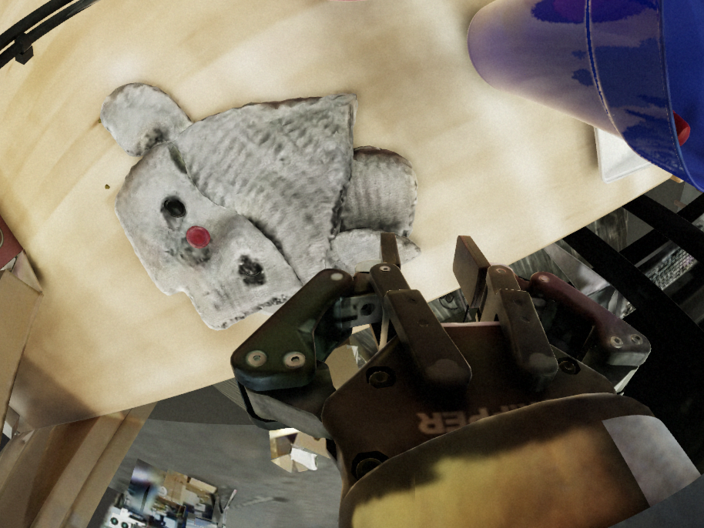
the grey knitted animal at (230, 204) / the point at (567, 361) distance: 7.8 inches
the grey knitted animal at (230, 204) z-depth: 7.8 inches
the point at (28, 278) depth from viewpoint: 8.1 inches
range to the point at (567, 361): 3.1 inches
